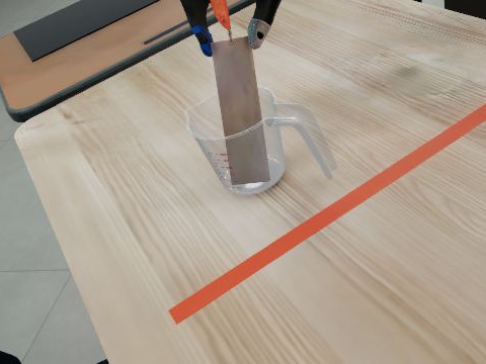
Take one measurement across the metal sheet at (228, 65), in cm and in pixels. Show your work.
True size ≈ 4.3 cm
Edge pixels: (214, 68), (254, 62)
Apparent size = √((254 − 214)² + (68 − 62)²) = 40 px
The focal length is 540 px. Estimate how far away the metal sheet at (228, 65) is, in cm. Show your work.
Depth = focal length × true size / apparent size = 540 × 4.3 / 40 = 58.0 cm
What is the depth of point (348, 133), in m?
0.60
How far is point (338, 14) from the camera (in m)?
0.84
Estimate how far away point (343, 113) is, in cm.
63.2
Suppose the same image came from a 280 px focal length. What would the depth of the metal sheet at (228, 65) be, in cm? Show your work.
Depth = focal length × true size / apparent size = 280 × 4.3 / 40 = 30.1 cm
